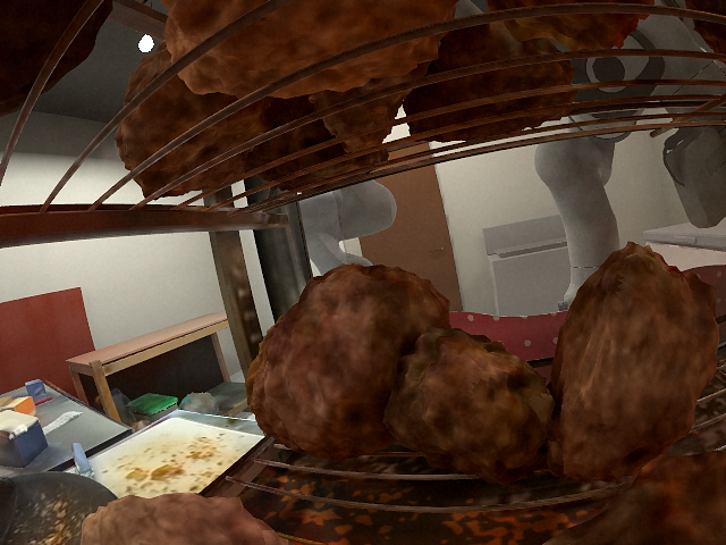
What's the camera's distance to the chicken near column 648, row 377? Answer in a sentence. The chicken near column 648, row 377 has a depth from the camera of 2.2 inches.
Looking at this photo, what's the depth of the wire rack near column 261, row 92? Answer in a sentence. From where the picture was taken, the wire rack near column 261, row 92 is about 2.3 inches away.
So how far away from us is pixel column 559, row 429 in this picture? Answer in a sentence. Pixel column 559, row 429 appears at a camera distance of 3.2 inches.
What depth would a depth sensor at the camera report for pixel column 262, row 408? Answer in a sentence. Looking through the camera, pixel column 262, row 408 is about 5.1 inches away.
